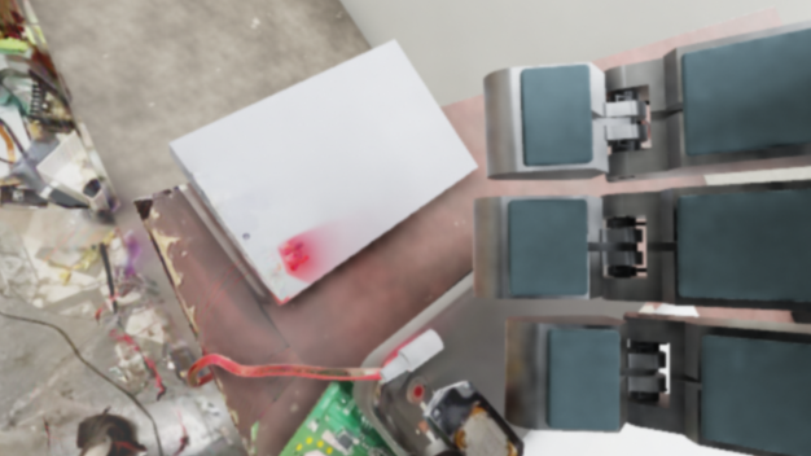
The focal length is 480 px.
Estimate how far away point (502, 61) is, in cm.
89.3
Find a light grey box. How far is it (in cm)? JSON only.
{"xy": [362, 127], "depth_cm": 24.1}
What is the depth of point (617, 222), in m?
0.117
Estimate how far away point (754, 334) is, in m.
0.100
